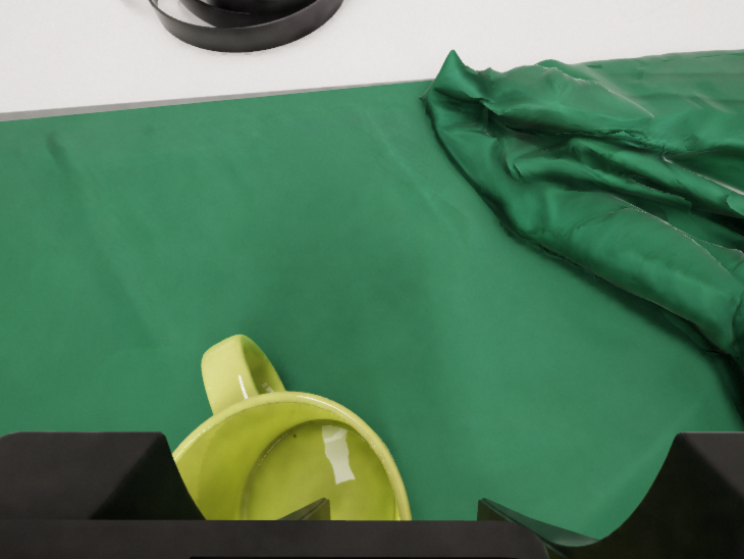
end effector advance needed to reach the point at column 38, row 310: 5 in
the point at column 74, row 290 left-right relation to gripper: Left
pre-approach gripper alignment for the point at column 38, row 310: 9 in to the left and 0 in up
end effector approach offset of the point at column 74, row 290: 5 in
